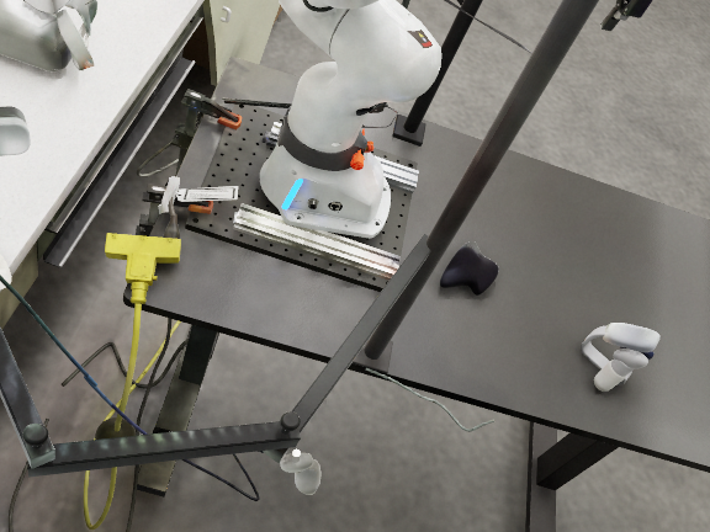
The range from the camera to the power splitter at (137, 271) is 3.8 ft.
The range from the camera to the white electronic gadget at (637, 345) is 4.0 ft.
The range from the camera to the point at (505, 203) is 4.9 ft.
The range from the camera to the point at (698, 410) is 4.4 ft.
The range from the camera to the warning tag at (207, 195) is 4.0 ft.
